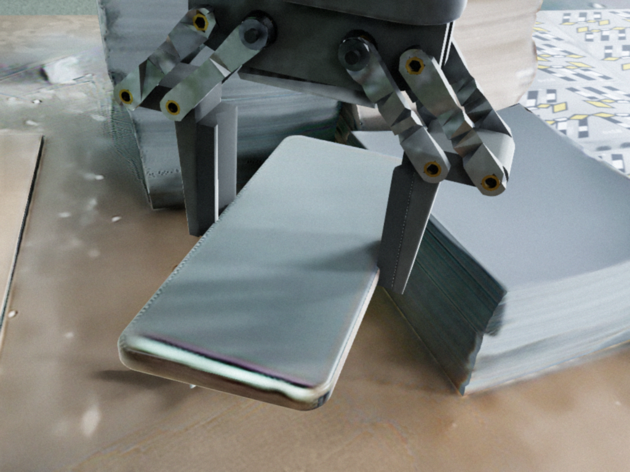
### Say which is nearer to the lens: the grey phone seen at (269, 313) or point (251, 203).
Weighing the grey phone seen at (269, 313) against point (251, 203) for camera distance, the nearer is the grey phone seen at (269, 313).

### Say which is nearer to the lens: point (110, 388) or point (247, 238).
Weighing point (110, 388) against point (247, 238) for camera distance, the nearer is point (247, 238).

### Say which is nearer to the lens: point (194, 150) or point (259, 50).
Weighing point (194, 150) against point (259, 50) for camera distance, the nearer is point (259, 50).

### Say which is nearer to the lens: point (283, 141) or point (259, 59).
Weighing point (283, 141) against point (259, 59) for camera distance, the nearer is point (259, 59).

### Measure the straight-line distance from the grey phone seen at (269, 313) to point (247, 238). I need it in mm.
distance from the grey phone seen at (269, 313) to point (247, 238) is roughly 45 mm

